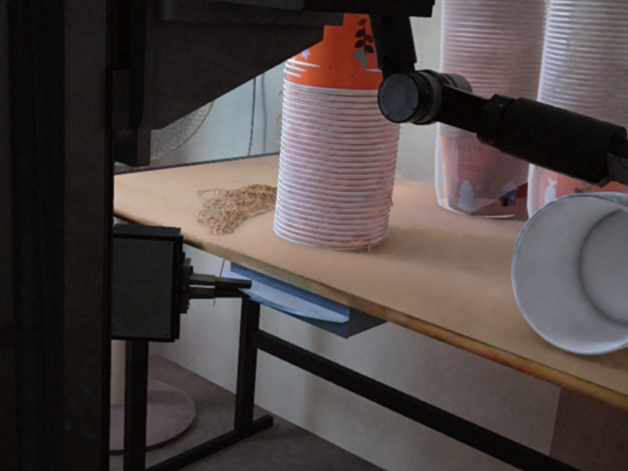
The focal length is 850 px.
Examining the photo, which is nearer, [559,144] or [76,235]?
[76,235]

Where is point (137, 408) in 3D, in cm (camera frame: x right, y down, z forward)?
(-34.5, 34.0, 166.8)

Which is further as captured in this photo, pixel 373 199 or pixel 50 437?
pixel 373 199

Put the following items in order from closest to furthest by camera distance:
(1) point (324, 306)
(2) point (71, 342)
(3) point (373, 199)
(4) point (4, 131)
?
(4) point (4, 131)
(2) point (71, 342)
(1) point (324, 306)
(3) point (373, 199)

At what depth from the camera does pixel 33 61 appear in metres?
0.584

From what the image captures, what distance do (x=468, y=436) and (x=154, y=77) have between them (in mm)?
1080

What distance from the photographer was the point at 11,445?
64.9cm

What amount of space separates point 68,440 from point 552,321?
20.94 inches

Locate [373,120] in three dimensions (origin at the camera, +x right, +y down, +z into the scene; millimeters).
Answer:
(79, -153, 1133)

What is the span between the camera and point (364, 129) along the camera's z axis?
1.127 m

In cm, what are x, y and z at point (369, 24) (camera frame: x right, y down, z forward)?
(7.1, -27.2, 109.7)

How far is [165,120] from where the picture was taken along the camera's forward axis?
2.135ft

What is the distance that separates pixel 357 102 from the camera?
43.85 inches

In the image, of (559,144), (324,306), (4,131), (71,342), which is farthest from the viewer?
(324,306)

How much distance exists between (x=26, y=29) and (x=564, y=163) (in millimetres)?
513

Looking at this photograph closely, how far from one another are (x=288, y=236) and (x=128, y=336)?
26.3cm

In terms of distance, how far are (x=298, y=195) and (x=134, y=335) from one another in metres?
0.291

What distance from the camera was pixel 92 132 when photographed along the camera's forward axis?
23.56 inches

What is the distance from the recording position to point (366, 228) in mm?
1177

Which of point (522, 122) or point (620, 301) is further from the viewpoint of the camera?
point (620, 301)

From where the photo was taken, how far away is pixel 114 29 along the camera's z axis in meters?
0.594

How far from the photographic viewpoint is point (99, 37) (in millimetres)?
584

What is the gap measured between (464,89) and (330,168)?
0.778ft
